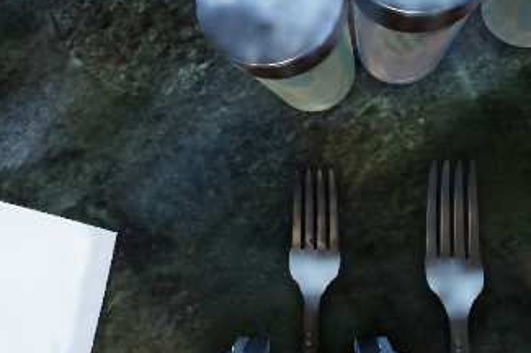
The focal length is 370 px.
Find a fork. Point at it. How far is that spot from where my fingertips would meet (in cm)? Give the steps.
Where the fingertips would meet: at (311, 352), depth ≈ 17.4 cm
Fork: at (461, 270), depth ≈ 17.0 cm
Forward = object depth − fingertip depth = 17.0 − 17.4 = -0.4 cm
Right of the fingertips ≈ 6.9 cm
Down from the fingertips ≈ -4.0 cm
Total distance = √(forward² + right² + down²) = √((-0.4)² + 6.9² + (-4.0)²) = 8.0 cm
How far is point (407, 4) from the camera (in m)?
0.098
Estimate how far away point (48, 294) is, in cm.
20.7
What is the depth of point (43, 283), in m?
0.208
